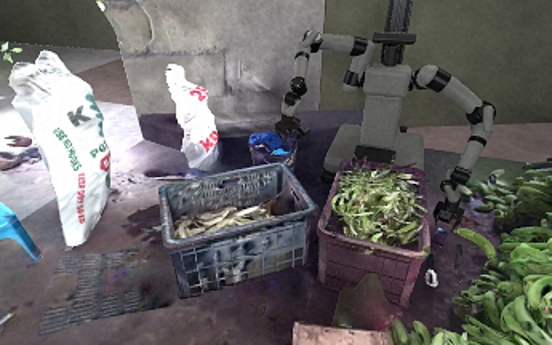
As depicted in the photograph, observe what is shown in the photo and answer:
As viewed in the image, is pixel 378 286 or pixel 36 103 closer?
pixel 378 286

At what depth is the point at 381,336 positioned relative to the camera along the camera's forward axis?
0.878 meters

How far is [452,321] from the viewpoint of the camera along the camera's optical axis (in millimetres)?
1157

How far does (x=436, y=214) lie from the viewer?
4.659ft

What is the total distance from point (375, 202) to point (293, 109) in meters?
0.491

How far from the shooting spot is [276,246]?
1.245m

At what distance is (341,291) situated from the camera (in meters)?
1.245

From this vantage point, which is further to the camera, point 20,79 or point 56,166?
point 56,166

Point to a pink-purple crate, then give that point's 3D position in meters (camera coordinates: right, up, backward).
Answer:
(338,248), at (0.211, -0.256, -1.143)

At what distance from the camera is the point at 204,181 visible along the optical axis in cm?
136.1

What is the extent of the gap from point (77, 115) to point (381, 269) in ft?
4.314

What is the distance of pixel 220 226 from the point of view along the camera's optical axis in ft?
4.329

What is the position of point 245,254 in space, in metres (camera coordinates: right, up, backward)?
(-0.111, -0.297, -1.214)

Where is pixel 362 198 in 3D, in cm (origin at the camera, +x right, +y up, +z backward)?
(32.1, -9.7, -125.1)

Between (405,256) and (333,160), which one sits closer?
(405,256)

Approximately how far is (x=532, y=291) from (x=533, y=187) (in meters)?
0.643

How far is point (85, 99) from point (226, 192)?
2.283ft

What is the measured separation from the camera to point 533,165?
5.199ft
